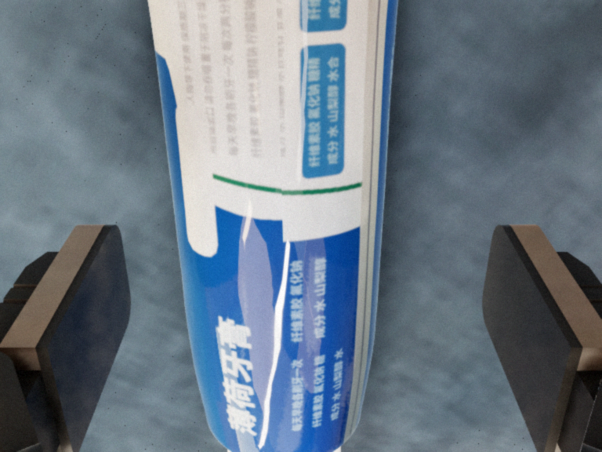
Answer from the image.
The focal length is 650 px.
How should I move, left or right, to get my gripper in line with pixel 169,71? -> left
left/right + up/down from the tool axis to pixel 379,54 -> right 1.3 cm, up 3.9 cm
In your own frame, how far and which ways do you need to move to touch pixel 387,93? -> right 1.5 cm, up 3.1 cm, forward 1.0 cm
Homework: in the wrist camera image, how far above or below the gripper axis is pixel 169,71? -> up 3.6 cm
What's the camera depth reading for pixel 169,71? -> 11.2 cm
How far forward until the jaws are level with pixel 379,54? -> 0.8 cm
